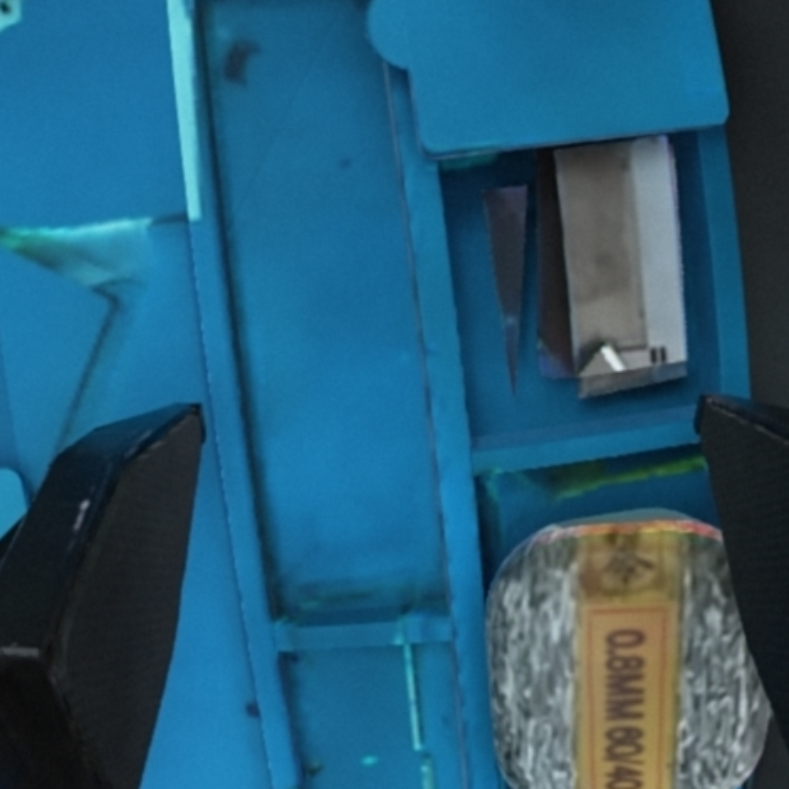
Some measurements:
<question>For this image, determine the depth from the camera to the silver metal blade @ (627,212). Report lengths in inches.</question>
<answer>Around 5.1 in.</answer>
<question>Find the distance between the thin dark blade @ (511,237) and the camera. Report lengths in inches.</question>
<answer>About 5.2 in.</answer>
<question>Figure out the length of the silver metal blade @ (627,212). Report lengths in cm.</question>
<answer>3.5 cm end to end.</answer>
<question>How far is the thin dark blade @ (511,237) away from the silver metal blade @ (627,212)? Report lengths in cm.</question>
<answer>1.9 cm or so.</answer>
